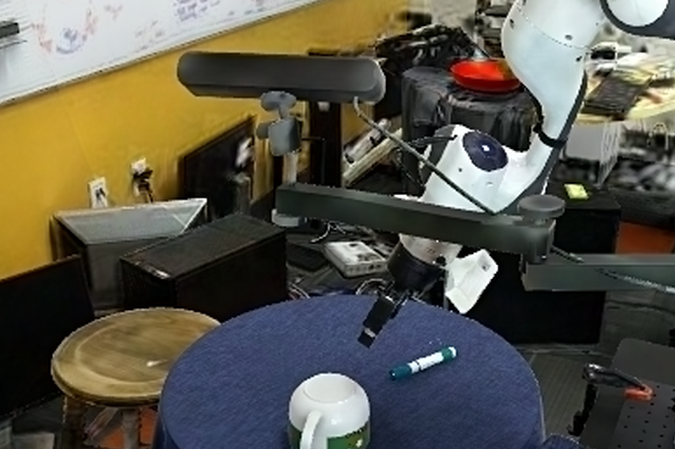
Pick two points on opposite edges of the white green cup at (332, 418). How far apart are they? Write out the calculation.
True size ≈ 11.4 cm
Edge pixels: (289, 418), (369, 418)
Size in pixels = 369 - 289 = 80 px
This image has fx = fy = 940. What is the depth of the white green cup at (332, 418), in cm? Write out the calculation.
Depth = focal length * true size / size in pixels = 940 * 11.4 / 80 = 133.9 cm
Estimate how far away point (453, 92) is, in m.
3.130
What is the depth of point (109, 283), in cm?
282.2
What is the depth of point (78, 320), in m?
2.467
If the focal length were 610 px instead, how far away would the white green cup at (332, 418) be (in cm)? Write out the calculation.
Depth = focal length * true size / size in pixels = 610 * 11.4 / 80 = 86.9 cm
